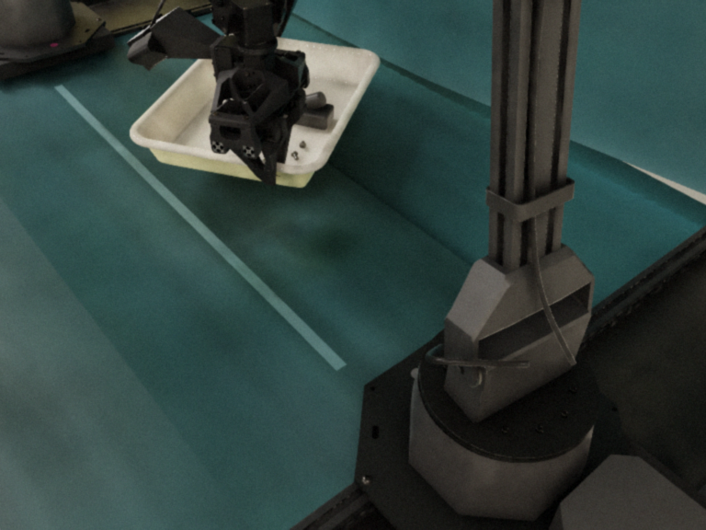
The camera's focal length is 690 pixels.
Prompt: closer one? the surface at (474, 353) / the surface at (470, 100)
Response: The surface at (474, 353).

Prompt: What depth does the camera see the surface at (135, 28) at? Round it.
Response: 111 cm.

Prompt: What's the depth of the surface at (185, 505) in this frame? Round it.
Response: 52 cm.

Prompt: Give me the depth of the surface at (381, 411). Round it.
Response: 54 cm.

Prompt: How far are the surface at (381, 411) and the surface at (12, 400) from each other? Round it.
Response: 32 cm.

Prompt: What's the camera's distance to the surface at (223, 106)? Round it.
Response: 62 cm.

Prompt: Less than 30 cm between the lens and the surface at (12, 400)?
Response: No.

